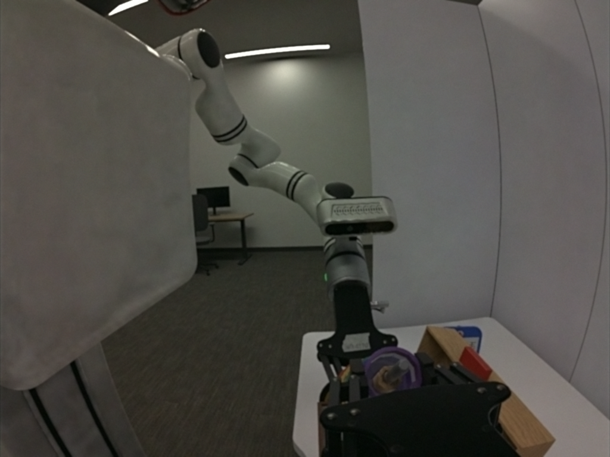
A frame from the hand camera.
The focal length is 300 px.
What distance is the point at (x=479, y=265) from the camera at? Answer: 813 mm
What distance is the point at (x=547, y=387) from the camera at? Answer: 434 mm
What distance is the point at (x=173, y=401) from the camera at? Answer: 1428 mm
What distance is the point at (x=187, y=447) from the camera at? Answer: 1088 mm
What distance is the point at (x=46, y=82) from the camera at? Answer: 108 mm
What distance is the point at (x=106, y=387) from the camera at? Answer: 336 mm
